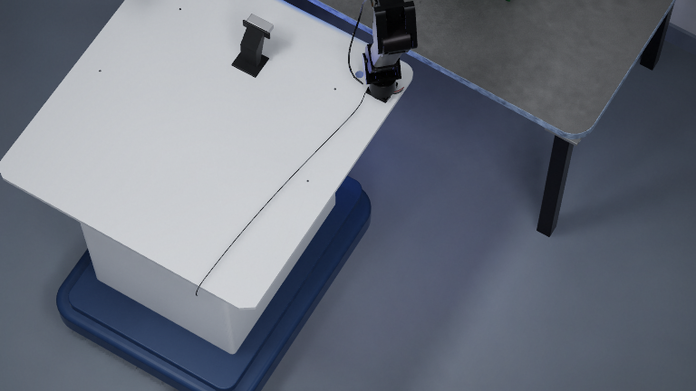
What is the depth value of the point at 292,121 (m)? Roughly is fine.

approx. 4.6 metres

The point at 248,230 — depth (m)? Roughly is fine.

approx. 4.4 metres

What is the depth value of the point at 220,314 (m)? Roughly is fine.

approx. 4.7 metres

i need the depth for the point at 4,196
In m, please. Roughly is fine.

approx. 5.3 metres

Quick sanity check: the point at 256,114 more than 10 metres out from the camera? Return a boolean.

false

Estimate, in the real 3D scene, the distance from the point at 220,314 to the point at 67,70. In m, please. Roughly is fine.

approx. 1.1 metres

